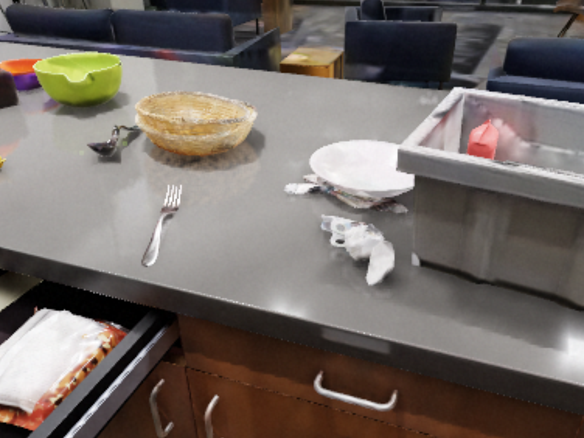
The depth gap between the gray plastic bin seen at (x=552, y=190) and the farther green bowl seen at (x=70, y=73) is eight hundred six millimetres.
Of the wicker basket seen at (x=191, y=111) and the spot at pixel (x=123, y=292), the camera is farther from the wicker basket seen at (x=191, y=111).
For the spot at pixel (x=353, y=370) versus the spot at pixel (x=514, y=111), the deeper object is the spot at pixel (x=514, y=111).
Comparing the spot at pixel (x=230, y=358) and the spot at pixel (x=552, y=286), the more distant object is the spot at pixel (x=230, y=358).
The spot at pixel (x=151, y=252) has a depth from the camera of seven hundred forty-four millimetres.
